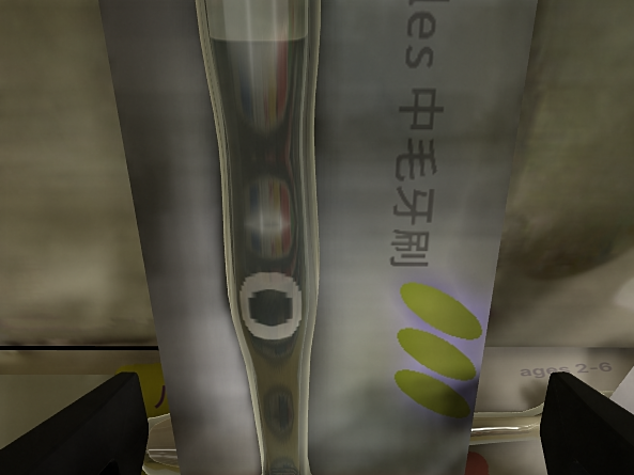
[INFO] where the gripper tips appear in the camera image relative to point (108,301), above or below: below
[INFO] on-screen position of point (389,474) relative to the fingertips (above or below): below
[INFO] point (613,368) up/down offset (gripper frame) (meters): 0.059 down
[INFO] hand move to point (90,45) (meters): 0.047 left, 0.052 up and 0.038 forward
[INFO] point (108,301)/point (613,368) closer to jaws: point (108,301)
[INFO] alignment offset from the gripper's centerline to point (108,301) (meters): 0.069 left and 0.029 down
